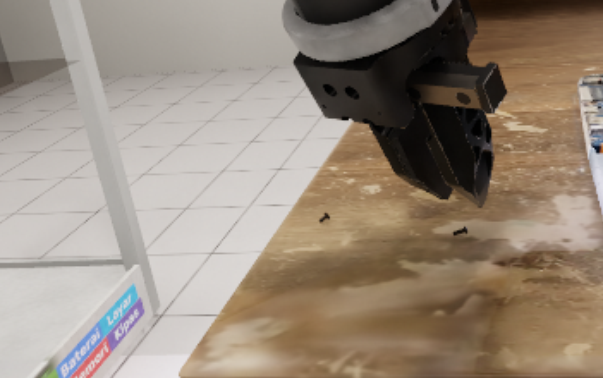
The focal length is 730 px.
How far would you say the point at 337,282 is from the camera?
304 mm

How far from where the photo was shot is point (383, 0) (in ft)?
0.749

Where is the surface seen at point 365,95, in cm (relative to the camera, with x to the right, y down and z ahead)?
(2.1, -3.1, 24.4)

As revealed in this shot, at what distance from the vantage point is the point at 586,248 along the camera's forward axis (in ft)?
0.961

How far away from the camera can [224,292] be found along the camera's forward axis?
1.908m

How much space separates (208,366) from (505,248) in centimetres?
13.0

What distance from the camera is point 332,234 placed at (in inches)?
13.64

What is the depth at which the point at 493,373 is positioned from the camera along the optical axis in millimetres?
232

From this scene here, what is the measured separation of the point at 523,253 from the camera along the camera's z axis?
0.979ft

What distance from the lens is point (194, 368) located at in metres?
0.268

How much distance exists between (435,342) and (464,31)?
0.111 meters

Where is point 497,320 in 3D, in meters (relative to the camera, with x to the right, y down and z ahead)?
(0.071, 0.048, 0.258)

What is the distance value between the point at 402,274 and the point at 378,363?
0.194 feet

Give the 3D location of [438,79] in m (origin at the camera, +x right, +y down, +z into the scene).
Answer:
(0.045, -0.036, 0.237)

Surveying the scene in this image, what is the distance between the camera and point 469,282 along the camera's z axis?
0.936ft
